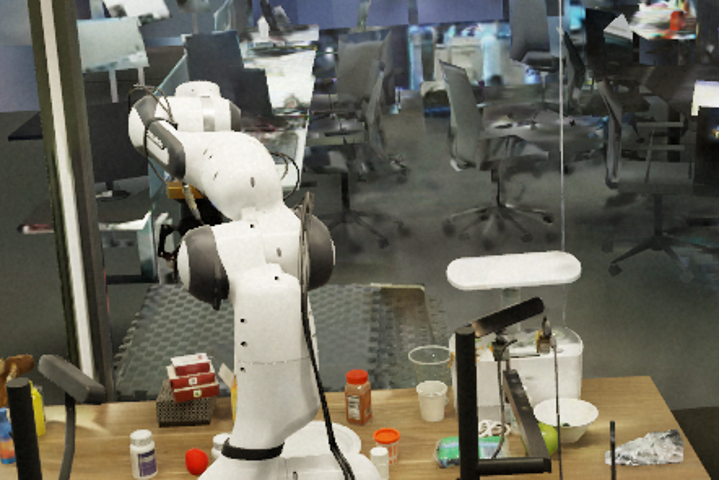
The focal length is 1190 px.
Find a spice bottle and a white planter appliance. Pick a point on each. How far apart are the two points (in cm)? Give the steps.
Spice bottle: pixel (353, 410), depth ≈ 240.6 cm
White planter appliance: pixel (495, 267), depth ≈ 237.3 cm
Offset in the image plane ≈ 40.7 cm
Depth offset = 240.6 - 237.3 = 3.3 cm
Distance = √(offset in the image plane² + depth offset²) = √(40.7² + 3.3²) = 40.8 cm
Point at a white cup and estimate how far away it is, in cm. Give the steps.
Location: (428, 402)
Edge pixels: (431, 381), (431, 421)
Size in the image = 421 - 381 = 40 px
Real size ≈ 8.3 cm
Depth = focal length × real size / size in the image = 1190 × 8.3 / 40 = 246.9 cm
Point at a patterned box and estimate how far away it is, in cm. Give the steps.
Location: (192, 412)
Edge pixels: (156, 398), (211, 416)
Size in the image = √((211 - 156)² + (416 - 398)²) = 58 px
Real size ≈ 11.9 cm
Depth = focal length × real size / size in the image = 1190 × 11.9 / 58 = 244.2 cm
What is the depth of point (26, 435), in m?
1.39
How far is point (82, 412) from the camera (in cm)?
254.7
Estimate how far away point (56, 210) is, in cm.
250.4
